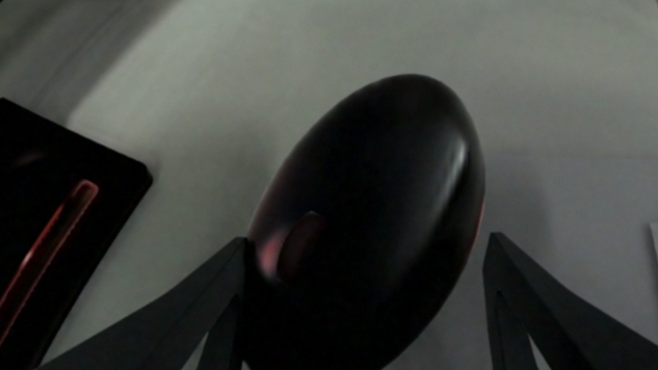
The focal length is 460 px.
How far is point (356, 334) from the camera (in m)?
0.098
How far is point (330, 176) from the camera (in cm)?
11.2
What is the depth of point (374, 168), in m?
0.112
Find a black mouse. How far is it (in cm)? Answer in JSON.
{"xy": [365, 235], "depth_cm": 10.4}
